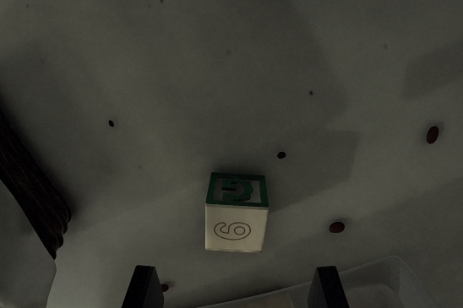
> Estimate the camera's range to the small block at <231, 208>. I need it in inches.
I'd estimate 5.2 inches.
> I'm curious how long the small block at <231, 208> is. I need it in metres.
Roughly 0.041 metres at its longest.
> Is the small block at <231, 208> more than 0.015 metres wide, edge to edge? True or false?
true
